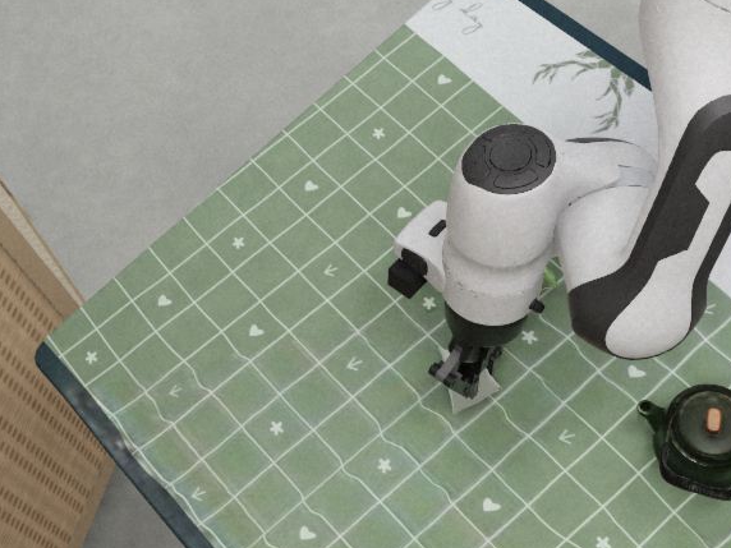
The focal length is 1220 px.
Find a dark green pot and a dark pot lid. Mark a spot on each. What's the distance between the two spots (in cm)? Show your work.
Dark green pot: at (672, 461), depth ≈ 110.3 cm
Dark pot lid: at (720, 420), depth ≈ 108.0 cm
Difference in the image plane ≈ 5.4 cm
Depth difference = 110.3 - 108.0 = 2.3 cm
Total distance = sqrt(difference in the image plane^2 + depth difference^2) = sqrt(5.4^2 + 2.3^2) = 5.9 cm
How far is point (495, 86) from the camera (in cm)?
137.4
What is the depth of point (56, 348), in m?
1.307
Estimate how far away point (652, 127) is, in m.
1.314
